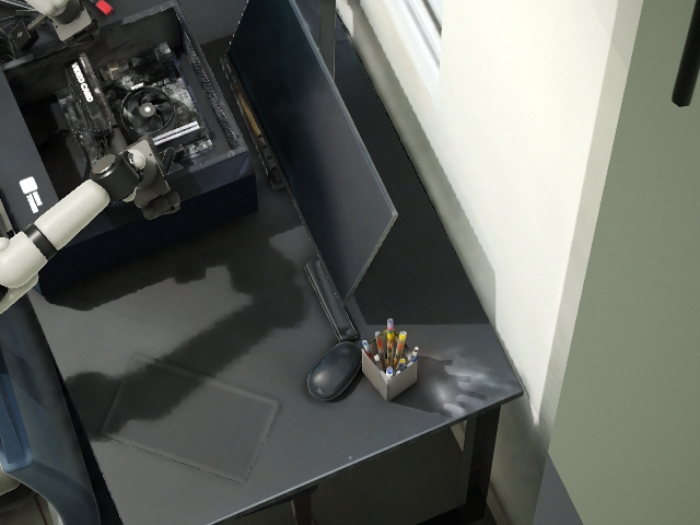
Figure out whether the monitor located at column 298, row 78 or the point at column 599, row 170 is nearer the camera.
the point at column 599, row 170
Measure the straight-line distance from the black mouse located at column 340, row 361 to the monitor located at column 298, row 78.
roughly 0.50 metres
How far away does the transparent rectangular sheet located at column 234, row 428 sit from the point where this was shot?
roughly 4.40 metres
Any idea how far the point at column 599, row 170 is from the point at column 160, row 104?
roughly 1.33 metres
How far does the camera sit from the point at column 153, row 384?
roughly 4.43 metres
